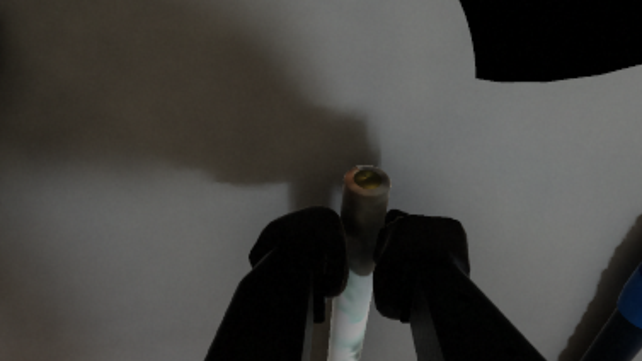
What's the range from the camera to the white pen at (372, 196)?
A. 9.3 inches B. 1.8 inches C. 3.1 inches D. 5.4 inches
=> C.
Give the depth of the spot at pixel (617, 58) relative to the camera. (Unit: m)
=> 0.015 metres.
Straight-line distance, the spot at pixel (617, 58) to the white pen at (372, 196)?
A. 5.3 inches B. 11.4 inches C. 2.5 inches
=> C.
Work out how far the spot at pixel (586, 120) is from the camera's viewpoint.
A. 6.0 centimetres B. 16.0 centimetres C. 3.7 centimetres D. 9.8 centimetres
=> D.
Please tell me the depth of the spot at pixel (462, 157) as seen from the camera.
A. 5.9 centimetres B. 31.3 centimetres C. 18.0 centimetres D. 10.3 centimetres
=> D.
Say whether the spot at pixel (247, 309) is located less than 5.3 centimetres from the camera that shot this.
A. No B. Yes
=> A.
